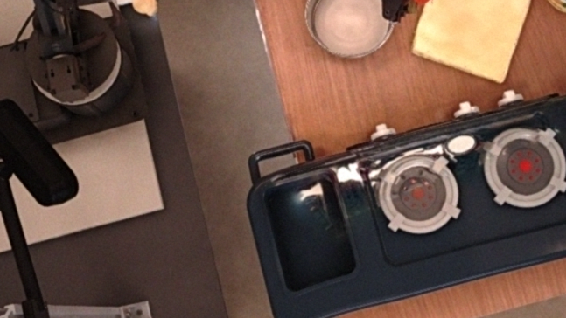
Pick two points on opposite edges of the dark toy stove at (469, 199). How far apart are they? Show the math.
Real size ≈ 16.4 cm
Opposite edges: (449, 119), (489, 276)
Apparent size = √((489 − 449)² + (276 − 119)²) = 162 px
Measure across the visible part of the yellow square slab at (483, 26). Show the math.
Real size ≈ 10.7 cm
Opposite edges: (424, 6), (518, 38)
Apparent size = √((518 − 424)² + (38 − 6)²) = 99 px
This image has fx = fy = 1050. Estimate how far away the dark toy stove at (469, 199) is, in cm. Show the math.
Distance = focal length × real size / apparent size = 1050 × 16.4 / 162 = 106.3 cm
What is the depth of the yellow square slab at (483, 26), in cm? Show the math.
Distance = focal length × real size / apparent size = 1050 × 10.7 / 99 = 113.5 cm
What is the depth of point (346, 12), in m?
1.158
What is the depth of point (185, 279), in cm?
110.9
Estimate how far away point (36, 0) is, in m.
0.877
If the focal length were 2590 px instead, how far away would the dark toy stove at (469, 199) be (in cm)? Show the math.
Distance = focal length × real size / apparent size = 2590 × 16.4 / 162 = 262.2 cm
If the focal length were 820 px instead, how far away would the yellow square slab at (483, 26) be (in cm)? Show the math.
Distance = focal length × real size / apparent size = 820 × 10.7 / 99 = 88.6 cm
